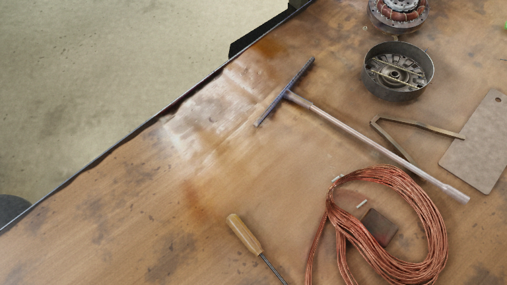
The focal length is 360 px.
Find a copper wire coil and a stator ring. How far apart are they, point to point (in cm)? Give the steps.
Copper wire coil: at (410, 190), depth ~ 63.3 cm
Stator ring: at (398, 26), depth ~ 78.9 cm
Gap across the image ~ 34.5 cm
Depth gap = 78.9 - 63.3 = 15.6 cm
Straight-line distance = sqrt(gap across the image**2 + depth gap**2) = sqrt(34.5**2 + 15.6**2) = 37.9 cm
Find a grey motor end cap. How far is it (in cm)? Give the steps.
Position in the image: (395, 55)
Edges: (363, 62), (430, 81)
Size in the image = sqrt((430 - 363)**2 + (81 - 62)**2) = 70 px
Actual size ~ 14.4 cm
Distance from the camera = focal length * actual size / size in the image = 360 * 14.4 / 70 = 74.1 cm
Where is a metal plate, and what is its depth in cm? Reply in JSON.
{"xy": [490, 129], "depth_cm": 70.8}
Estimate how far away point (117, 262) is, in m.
0.62
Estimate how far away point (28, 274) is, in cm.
61.8
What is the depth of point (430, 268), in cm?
57.3
